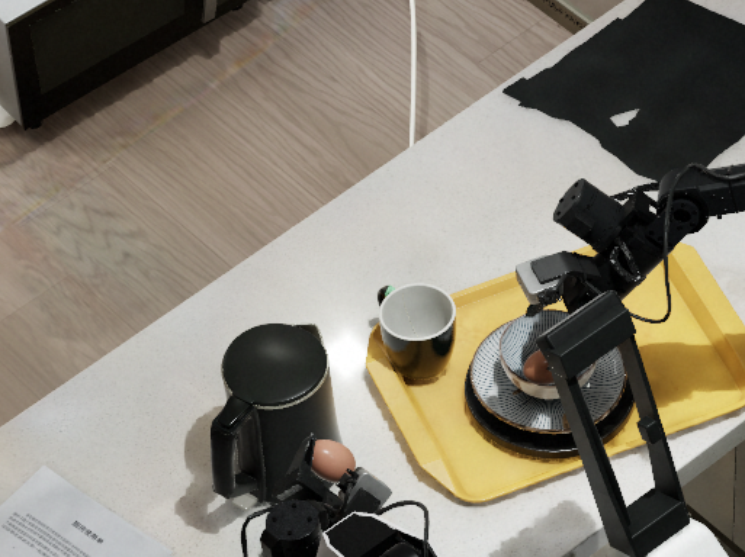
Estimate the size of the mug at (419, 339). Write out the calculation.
Physical size ≈ 11.5 cm
Edges: (415, 283), (422, 379)
Apparent size = sqrt((422 - 415)^2 + (379 - 283)^2) = 96 px
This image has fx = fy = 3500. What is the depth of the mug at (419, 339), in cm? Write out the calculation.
Depth = focal length * physical size / apparent size = 3500 * 11.5 / 96 = 419.3 cm
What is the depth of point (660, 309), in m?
4.205
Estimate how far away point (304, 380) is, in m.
3.969
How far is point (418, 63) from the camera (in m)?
5.703
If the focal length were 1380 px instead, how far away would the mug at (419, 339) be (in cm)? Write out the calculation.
Depth = focal length * physical size / apparent size = 1380 * 11.5 / 96 = 165.3 cm
